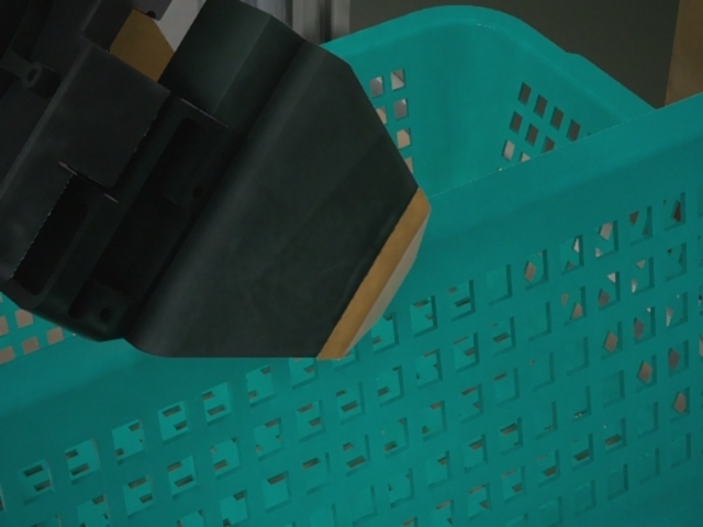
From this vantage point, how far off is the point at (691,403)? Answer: 47.7 centimeters.
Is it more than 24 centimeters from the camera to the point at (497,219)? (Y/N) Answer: Y.
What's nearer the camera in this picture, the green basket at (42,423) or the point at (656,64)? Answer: The green basket at (42,423).
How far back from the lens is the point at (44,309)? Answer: 30.7 centimeters.
